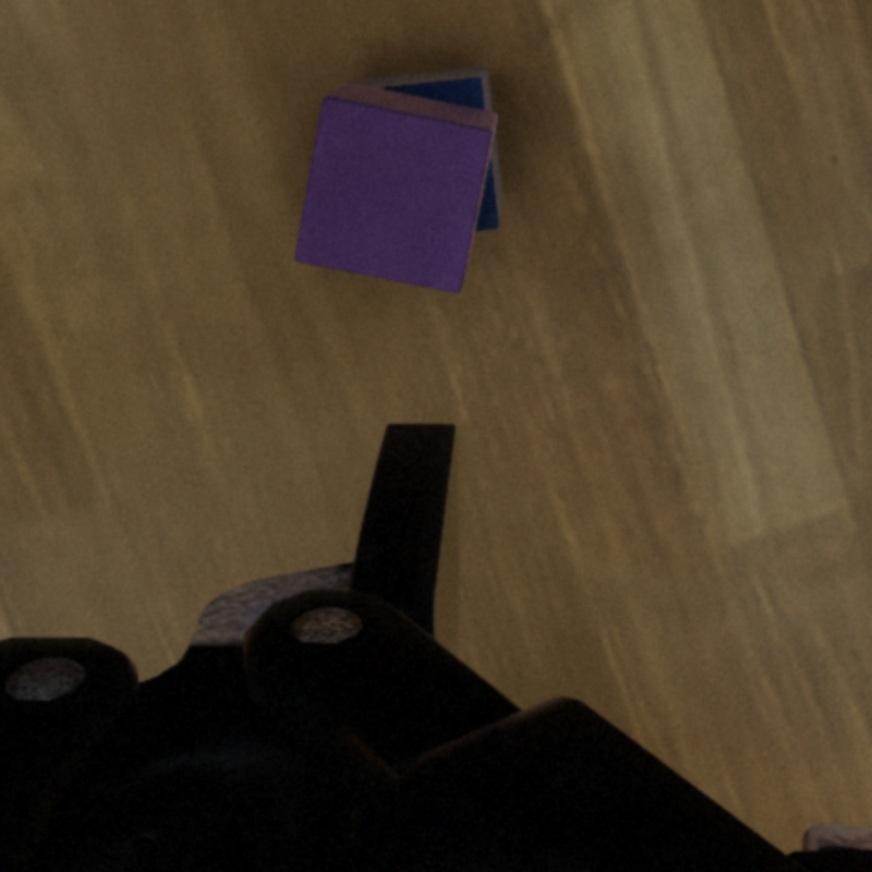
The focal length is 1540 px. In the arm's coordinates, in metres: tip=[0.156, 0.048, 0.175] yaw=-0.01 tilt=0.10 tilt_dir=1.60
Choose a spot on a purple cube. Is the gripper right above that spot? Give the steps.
Purple cube: at (369, 207)
Going straight down, the gripper lands at: (717, 258)
Error right in the picture ≈ -0.057 m
Error up in the picture ≈ 0.017 m
Picture right, in the arm's axes = (cos(yaw), sin(yaw)) = (cos(-0.01), sin(-0.01)) = (1.000, -0.010)
Picture up, in the arm's axes = (-sin(yaw), cos(yaw)) = (0.010, 1.000)
Move = error right * picture right + error up * picture up = -0.057 * (1.000, -0.010) + 0.017 * (0.010, 1.000) = (-0.057, 0.018) m
New position = tip + move = (0.156, 0.048) + (-0.057, 0.018) = (0.099, 0.066) m
Length of the move = sqrt((-0.057)^2 + 0.018^2) = 0.060 m
Lined up (within 0.02 m)? 0.060 >= 0.02, so no
